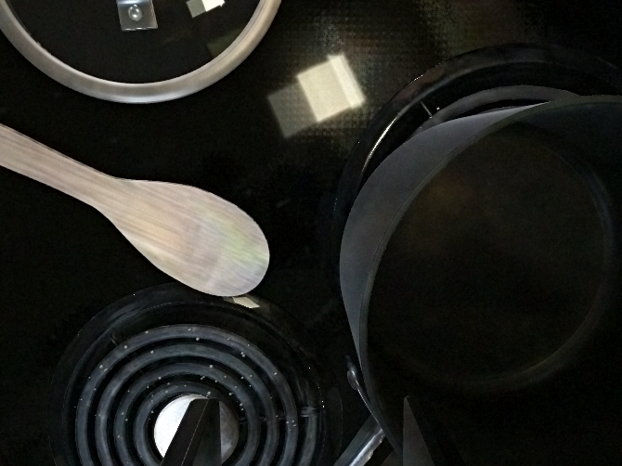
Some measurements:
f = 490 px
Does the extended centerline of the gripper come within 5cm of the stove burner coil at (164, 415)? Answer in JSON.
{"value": false}
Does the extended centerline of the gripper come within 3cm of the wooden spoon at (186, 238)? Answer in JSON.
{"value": false}
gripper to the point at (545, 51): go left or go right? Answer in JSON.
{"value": "right"}
